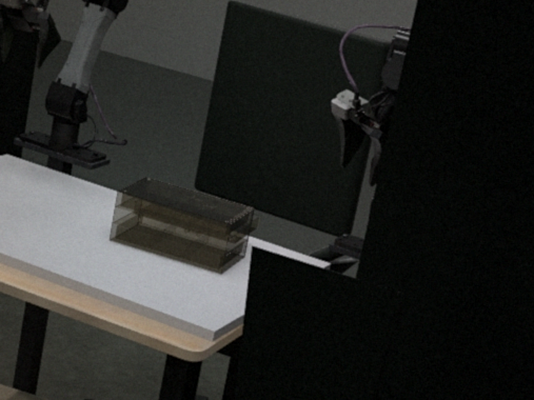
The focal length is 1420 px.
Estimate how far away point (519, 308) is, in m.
1.745
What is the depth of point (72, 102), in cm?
314.8
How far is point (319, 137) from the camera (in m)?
3.458
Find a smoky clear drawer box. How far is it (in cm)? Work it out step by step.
Location: (197, 230)
Endpoints: (115, 206), (247, 244)
Size in the image = sqrt((247 - 115)^2 + (244 - 206)^2) = 137 px
Real size: about 26.9 cm
Depth = focal length * real size / size in the image = 1420 * 26.9 / 137 = 278.8 cm
